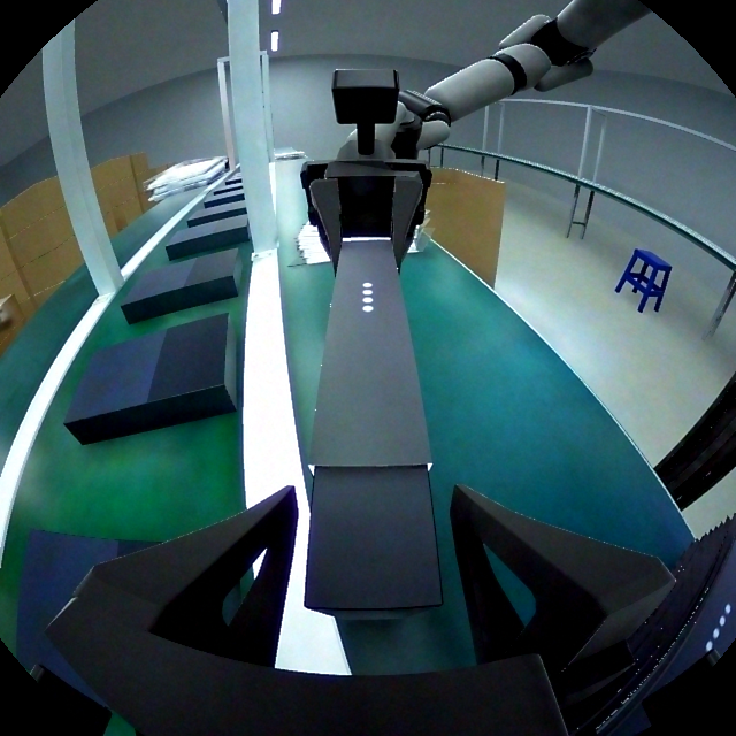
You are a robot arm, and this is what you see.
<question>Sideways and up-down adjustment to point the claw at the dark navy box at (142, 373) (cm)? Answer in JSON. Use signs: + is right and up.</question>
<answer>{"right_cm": -20.3, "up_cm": 0.6}</answer>
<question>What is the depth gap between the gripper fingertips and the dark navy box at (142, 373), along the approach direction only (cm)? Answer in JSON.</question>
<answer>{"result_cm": 13.2}</answer>
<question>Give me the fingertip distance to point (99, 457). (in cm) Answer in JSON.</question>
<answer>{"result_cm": 25.9}</answer>
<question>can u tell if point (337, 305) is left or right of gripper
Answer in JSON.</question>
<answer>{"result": "left"}</answer>
